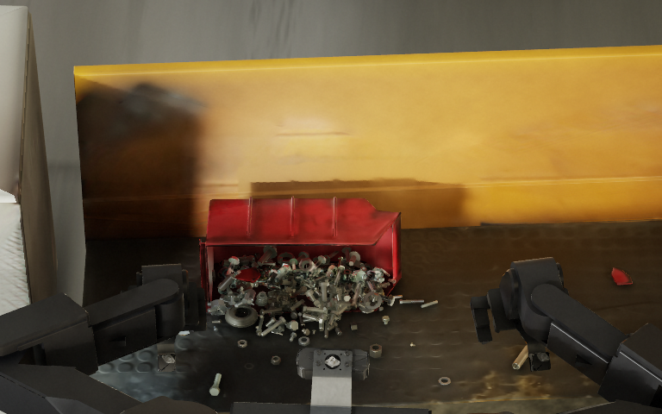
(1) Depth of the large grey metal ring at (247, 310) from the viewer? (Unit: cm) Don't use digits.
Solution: Four hundred nine centimetres
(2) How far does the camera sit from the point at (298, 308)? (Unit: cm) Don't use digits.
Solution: Four hundred ten centimetres
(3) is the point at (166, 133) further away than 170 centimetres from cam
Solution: Yes
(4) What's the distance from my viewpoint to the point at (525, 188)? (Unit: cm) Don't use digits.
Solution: Four hundred twenty-five centimetres
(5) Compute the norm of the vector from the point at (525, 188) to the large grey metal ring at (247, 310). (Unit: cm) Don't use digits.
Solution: Fifty centimetres
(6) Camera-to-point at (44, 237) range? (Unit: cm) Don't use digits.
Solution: Four hundred twenty centimetres
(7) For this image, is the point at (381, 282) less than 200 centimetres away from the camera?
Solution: No
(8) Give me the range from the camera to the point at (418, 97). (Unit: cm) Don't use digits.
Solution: Four hundred fourteen centimetres
